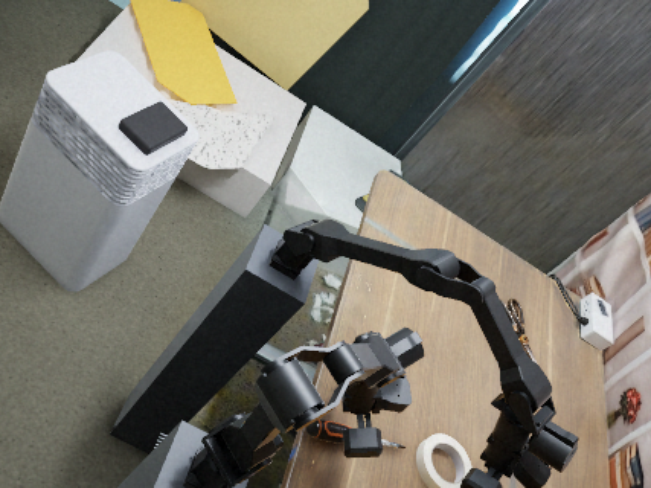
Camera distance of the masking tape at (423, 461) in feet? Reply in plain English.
The photo places the masking tape at (423, 461) at a depth of 4.6 ft.
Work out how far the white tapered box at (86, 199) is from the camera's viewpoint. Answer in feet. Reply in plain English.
Measured from the camera, the white tapered box at (86, 199) is 6.5 ft away.
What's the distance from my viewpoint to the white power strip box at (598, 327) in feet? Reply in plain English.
The photo places the white power strip box at (598, 327) at a depth of 6.3 ft.
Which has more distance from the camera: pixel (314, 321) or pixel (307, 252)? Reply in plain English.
Out of pixel (307, 252) and pixel (314, 321), the one further from the camera is pixel (314, 321).
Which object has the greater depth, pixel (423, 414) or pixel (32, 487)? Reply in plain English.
Measured from the camera, the farther of pixel (423, 414) and pixel (32, 487) is pixel (32, 487).
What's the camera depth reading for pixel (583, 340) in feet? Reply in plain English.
The distance between the camera and pixel (583, 340) comes out to 6.3 ft.
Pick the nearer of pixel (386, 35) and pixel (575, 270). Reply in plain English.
Looking at pixel (386, 35) and pixel (575, 270), what sits nearer the lens is pixel (575, 270).
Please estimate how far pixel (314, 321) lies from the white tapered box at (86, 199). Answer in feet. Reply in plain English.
The distance of pixel (314, 321) from the white tapered box at (86, 199) is about 3.3 ft.
